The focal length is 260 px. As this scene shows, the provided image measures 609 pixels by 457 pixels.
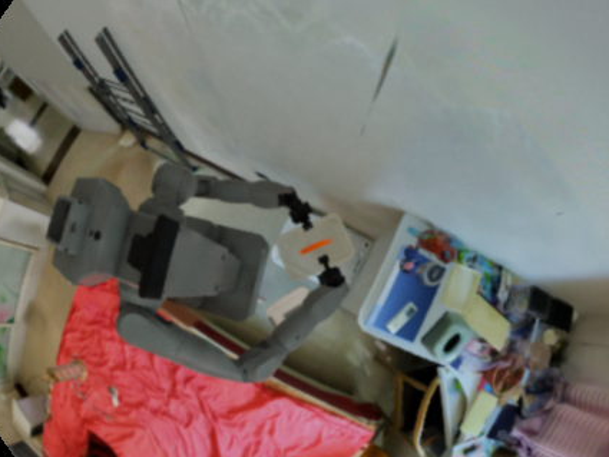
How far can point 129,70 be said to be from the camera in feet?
2.762

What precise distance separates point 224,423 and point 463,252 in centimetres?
131.0

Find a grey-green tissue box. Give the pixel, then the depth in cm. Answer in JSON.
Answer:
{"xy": [449, 327], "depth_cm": 72.7}

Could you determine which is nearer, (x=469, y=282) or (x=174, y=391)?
(x=469, y=282)

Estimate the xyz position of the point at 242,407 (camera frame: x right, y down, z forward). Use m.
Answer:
(-0.292, 0.829, 0.979)

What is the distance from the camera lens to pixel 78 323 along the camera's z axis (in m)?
1.044

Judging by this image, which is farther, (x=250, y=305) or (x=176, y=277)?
(x=250, y=305)

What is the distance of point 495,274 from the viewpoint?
0.813 m

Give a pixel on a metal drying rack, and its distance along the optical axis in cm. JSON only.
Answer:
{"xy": [144, 100], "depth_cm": 103.1}

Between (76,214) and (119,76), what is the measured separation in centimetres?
77.9

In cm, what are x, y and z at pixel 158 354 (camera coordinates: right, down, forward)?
(-42.1, 35.9, 60.0)

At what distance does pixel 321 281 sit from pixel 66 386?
1816 millimetres

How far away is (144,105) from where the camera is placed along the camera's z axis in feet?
3.446

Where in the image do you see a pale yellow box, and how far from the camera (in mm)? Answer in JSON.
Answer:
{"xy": [472, 419], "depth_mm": 658}

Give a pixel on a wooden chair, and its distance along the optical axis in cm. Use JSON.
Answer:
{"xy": [416, 413], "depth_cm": 101.1}

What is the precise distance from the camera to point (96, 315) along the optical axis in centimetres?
106.4

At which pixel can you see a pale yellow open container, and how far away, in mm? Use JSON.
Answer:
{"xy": [466, 285], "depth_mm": 839}

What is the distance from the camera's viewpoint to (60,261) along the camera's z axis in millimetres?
460

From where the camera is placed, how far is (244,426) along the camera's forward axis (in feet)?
3.135

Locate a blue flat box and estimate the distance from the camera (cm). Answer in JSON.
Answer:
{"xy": [393, 290], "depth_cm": 82.9}

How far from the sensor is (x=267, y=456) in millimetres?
912

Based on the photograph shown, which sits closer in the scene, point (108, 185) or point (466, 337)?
point (108, 185)

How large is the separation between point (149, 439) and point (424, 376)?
1531 mm
